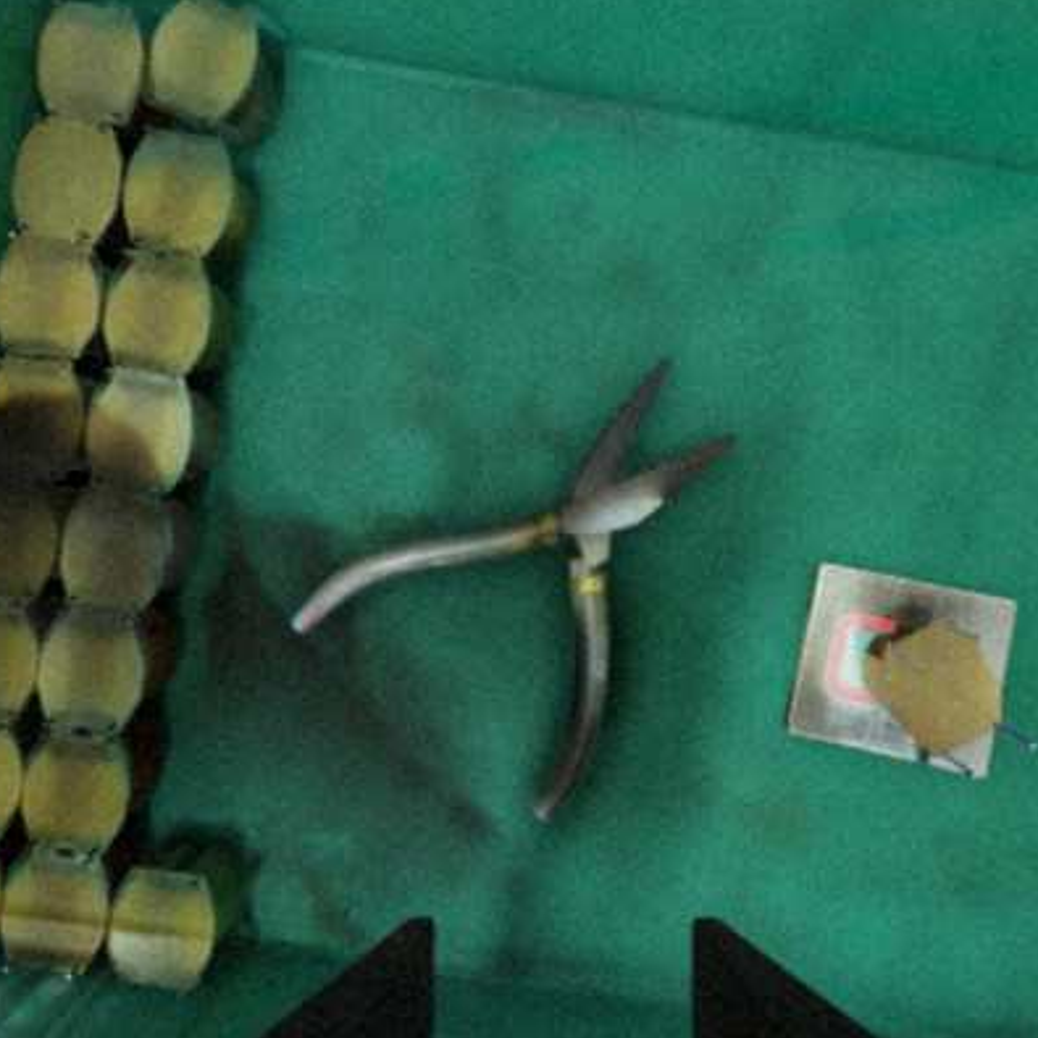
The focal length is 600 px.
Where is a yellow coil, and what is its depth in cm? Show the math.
Location: (59, 881)
Opposite edges: (10, 871), (107, 924)
Size in the image = √((107 - 10)² + (924 - 871)²) = 111 px
True size ≈ 2.8 cm
Distance from the camera = focal length × true size / size in the image = 600 × 2.8 / 111 = 15.1 cm
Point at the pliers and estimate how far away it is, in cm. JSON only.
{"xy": [589, 503], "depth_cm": 16.3}
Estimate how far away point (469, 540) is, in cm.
16.0
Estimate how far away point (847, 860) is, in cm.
17.3
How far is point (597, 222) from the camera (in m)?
0.17
